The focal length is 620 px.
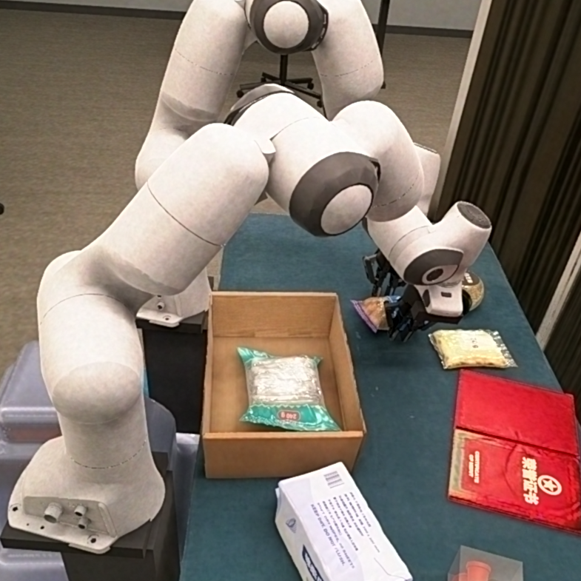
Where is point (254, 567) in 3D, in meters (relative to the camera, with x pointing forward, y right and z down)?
(0.887, -0.051, 0.400)

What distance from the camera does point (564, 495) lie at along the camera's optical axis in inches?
39.83

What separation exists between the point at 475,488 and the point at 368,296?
1.764 ft

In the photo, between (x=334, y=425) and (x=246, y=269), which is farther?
(x=246, y=269)

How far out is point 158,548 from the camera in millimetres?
941

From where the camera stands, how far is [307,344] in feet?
4.192

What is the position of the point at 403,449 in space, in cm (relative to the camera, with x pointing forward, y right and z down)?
(107.6, 19.9, 28.0)

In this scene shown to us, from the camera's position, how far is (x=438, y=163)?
1246mm

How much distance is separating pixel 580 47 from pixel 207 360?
1.240m

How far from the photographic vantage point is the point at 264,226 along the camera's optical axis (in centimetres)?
165.0

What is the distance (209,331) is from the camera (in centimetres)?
112.7

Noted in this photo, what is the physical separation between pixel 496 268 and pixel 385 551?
0.944 metres

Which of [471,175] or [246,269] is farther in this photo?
[471,175]

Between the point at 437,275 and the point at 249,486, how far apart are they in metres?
0.466

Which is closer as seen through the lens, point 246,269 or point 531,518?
point 531,518

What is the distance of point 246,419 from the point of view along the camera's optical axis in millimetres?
1054

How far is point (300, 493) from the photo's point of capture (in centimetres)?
87.6

